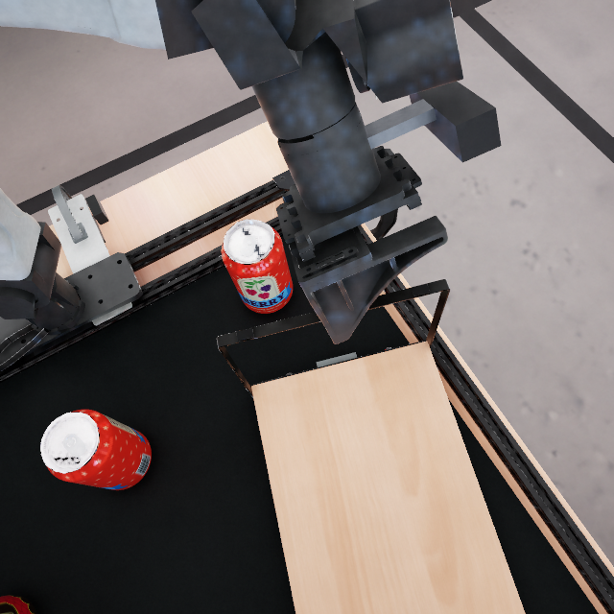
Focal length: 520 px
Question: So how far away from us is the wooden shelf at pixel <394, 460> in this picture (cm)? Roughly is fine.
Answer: 51

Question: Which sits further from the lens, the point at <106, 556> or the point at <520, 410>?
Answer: point at <520, 410>

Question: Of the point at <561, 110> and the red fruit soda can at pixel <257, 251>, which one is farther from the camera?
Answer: point at <561, 110>

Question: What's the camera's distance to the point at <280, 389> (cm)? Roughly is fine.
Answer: 55

